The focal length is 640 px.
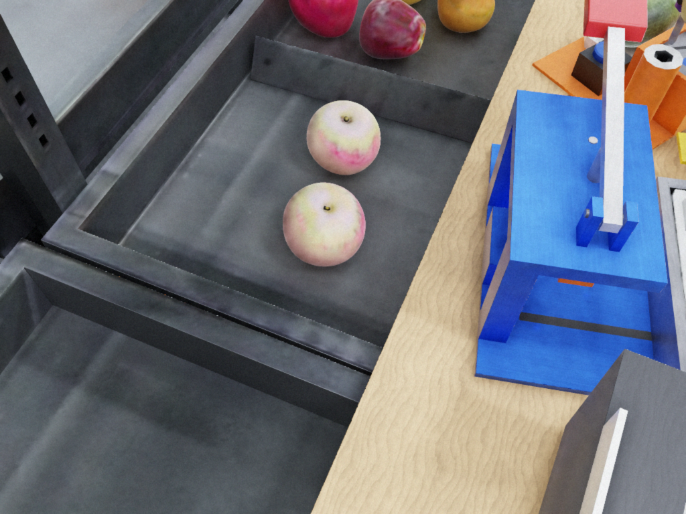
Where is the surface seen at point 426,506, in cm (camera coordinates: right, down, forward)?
(5.9, 17.6, 45.3)

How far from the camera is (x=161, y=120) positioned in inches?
27.16

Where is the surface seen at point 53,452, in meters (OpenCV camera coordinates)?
(-0.254, 0.171, 0.564)

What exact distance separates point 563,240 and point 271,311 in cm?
25.5

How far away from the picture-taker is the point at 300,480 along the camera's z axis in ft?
1.808

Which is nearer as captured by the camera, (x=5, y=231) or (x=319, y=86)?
(x=5, y=231)

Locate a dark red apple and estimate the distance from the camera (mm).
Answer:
(404, 39), 798 mm

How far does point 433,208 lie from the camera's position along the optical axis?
71.4 cm

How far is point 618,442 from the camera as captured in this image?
31.1 cm

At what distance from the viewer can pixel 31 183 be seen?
600mm

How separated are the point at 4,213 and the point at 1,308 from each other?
5.25 inches

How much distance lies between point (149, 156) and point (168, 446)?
0.302m

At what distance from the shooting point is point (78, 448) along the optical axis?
0.566 meters

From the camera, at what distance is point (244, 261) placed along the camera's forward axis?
674 millimetres

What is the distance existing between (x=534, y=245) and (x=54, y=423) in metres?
0.444

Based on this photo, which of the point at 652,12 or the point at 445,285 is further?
the point at 652,12

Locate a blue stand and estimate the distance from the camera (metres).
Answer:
(567, 275), 0.423 metres

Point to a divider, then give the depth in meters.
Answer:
[434,117], 0.767 meters

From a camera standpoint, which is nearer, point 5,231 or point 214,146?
point 5,231

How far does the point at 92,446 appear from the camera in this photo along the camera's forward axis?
567 millimetres

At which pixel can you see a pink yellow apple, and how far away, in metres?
(333, 228), 0.612 metres
